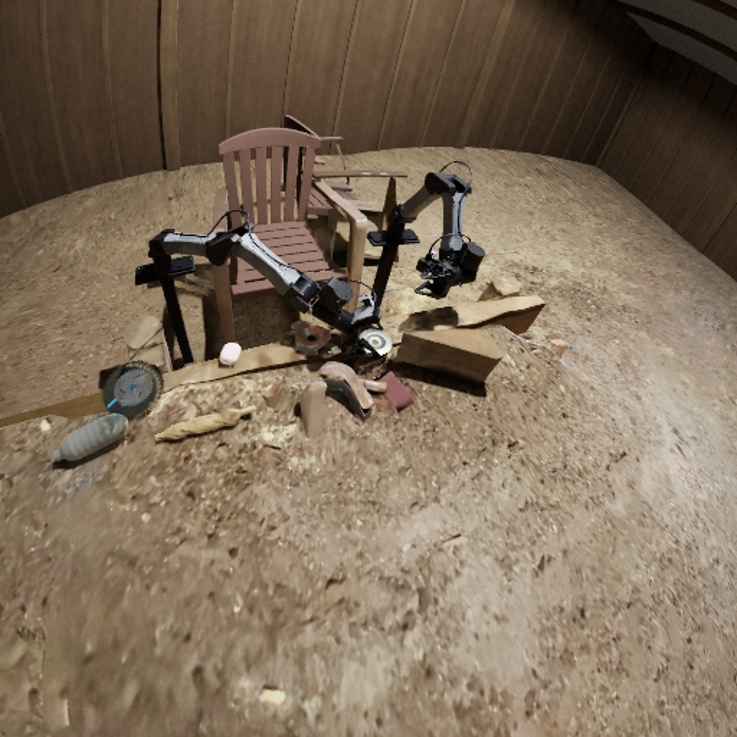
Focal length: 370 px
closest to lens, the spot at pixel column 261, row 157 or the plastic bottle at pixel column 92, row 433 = The plastic bottle at pixel column 92, row 433.
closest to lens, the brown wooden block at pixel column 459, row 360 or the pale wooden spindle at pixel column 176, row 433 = The pale wooden spindle.
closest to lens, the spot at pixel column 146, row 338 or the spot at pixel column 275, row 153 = The spot at pixel column 146, row 338.
